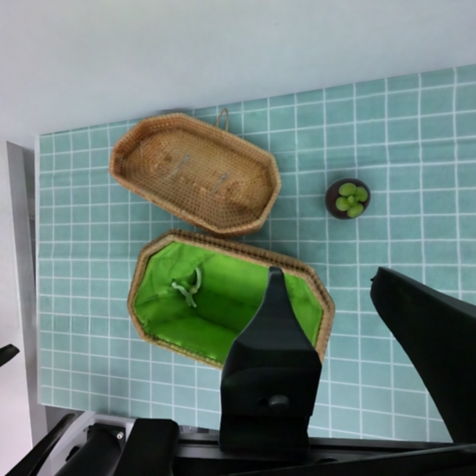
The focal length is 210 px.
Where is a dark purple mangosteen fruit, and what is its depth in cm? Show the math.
Location: (356, 200)
Endpoints: (332, 183), (362, 213)
Size in the image = √((362 - 332)² + (213 - 183)²) = 42 px
Real size ≈ 6.2 cm
Depth = focal length · real size / size in the image = 210 · 6.2 / 42 = 31.0 cm
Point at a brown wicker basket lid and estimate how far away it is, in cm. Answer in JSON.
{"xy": [178, 156], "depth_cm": 36.7}
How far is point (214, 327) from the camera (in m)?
0.345
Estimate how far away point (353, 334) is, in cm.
34.6
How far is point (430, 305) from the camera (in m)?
0.084
